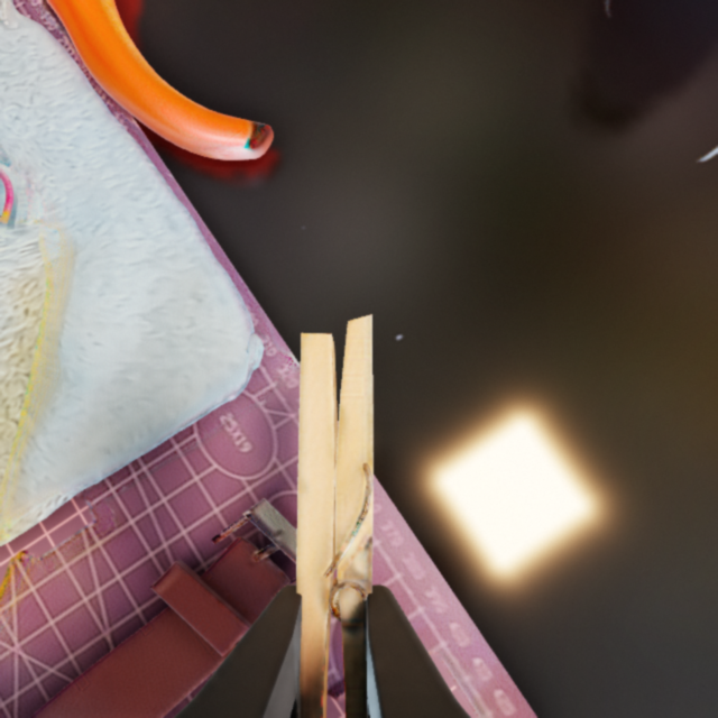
Of the wooden clothespin near [325, 508] and the orange-handled clippers near [149, 99], which sits deeper in the scene? Answer: orange-handled clippers
What distance is there between pixel [156, 95] and the orange-handled clippers near [149, 99]? Use centimetres. Answer: 0.2
At what distance from the camera does pixel [64, 371] appear? Use centimetres. Answer: 17.8
Is pixel [390, 549] less than 31 cm from the camera? True or false? Answer: True
distance camera pixel [156, 95]
Use centimetres. Answer: 18.8
Quick check: how far is the wooden clothespin near [325, 508] from pixel [204, 66]? Use centimetres. Answer: 16.1
